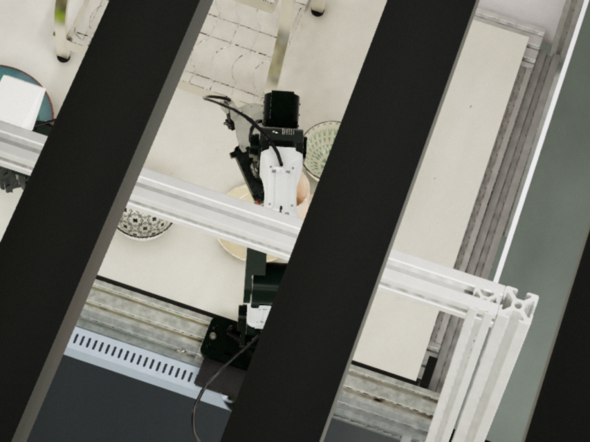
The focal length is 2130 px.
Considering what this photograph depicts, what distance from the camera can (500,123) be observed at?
371.7 centimetres

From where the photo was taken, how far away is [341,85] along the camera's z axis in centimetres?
373.3

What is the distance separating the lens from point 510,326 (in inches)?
98.27

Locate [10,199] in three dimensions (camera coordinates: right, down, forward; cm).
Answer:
(-48.0, -3.7, 359.4)

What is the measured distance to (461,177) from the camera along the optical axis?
3.665 meters

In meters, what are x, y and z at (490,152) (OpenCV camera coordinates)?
(0.338, -0.119, 3.691)

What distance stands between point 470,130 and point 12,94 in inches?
52.67

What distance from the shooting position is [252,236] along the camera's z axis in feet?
8.158

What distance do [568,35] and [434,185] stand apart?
1.248 feet

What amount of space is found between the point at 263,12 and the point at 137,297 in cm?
59.9

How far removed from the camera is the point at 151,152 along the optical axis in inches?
143.72

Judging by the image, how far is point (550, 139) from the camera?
4.585 m

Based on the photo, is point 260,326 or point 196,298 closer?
point 260,326

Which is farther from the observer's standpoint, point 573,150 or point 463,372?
point 573,150

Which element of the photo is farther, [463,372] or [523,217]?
[523,217]

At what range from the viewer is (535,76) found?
3.805 meters

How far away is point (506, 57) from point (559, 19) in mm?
117
